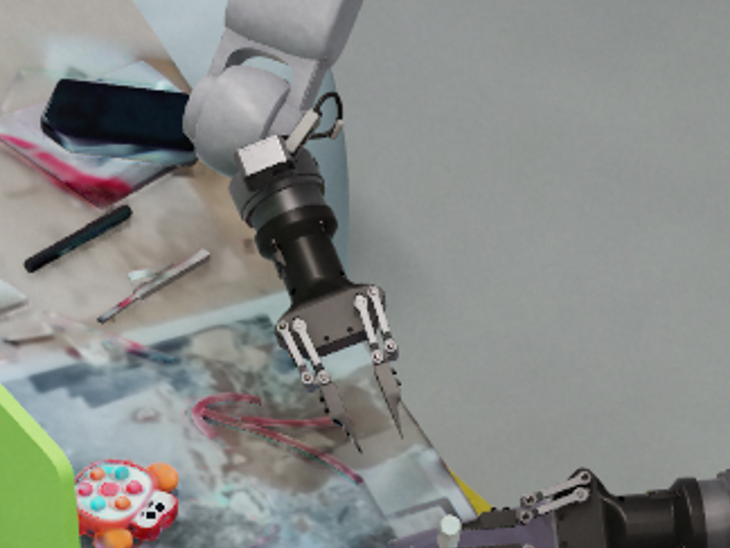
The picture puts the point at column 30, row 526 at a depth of 1.20m.
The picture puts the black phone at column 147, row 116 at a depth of 2.33m.
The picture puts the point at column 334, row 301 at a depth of 1.73m.
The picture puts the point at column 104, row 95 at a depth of 2.36m.
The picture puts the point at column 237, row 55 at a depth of 1.81m.
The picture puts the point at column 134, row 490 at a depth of 1.91m.
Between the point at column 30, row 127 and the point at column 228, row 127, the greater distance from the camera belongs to the point at column 30, row 127.
